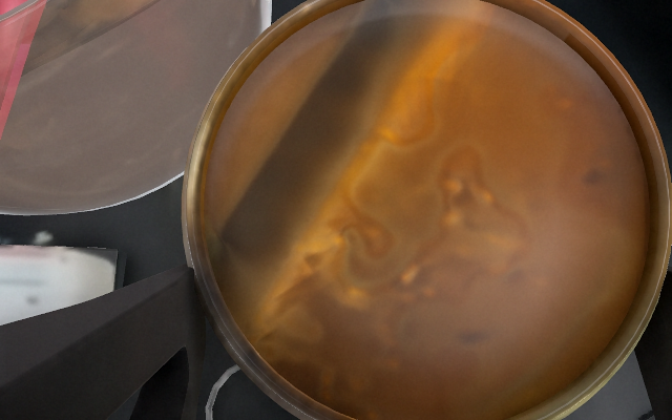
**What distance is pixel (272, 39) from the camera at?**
Estimated at 12 centimeters.

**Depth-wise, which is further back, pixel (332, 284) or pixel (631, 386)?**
Pixel (631, 386) lies farther out.

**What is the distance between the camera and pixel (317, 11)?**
I'd estimate 12 centimeters.

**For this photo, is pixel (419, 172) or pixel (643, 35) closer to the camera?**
That would be pixel (419, 172).

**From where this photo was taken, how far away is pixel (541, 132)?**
Pixel (541, 132) sits about 12 centimeters away.

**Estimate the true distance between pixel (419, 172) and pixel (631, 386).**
Approximately 9 centimeters.

